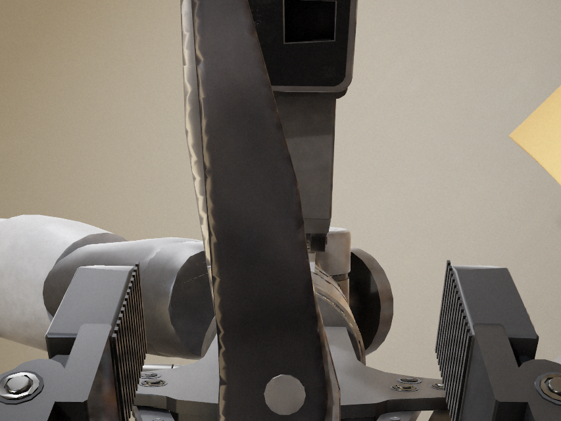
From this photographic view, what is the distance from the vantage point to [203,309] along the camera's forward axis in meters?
0.42

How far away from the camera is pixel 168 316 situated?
41.2 centimetres

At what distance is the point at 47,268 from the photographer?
492 mm

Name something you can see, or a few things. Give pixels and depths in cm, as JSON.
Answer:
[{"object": "scissors", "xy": [220, 123], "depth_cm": 11.2}]

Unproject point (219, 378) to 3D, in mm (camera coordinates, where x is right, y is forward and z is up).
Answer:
(-9, 117, -24)

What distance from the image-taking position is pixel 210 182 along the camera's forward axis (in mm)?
113

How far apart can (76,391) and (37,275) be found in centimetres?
41.9

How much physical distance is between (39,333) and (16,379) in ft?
1.41

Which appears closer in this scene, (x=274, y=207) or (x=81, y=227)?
(x=274, y=207)

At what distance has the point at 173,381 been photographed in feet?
0.63

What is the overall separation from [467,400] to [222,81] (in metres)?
0.05

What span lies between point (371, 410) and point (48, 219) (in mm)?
404

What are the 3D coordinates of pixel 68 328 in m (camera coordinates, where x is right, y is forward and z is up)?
(-0.027, 0.104, -0.015)

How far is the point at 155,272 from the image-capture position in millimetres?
423

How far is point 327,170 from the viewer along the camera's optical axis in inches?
11.23

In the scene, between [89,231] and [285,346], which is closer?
[285,346]

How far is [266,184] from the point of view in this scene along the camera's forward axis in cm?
11.3

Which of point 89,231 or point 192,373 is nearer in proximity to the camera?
point 192,373
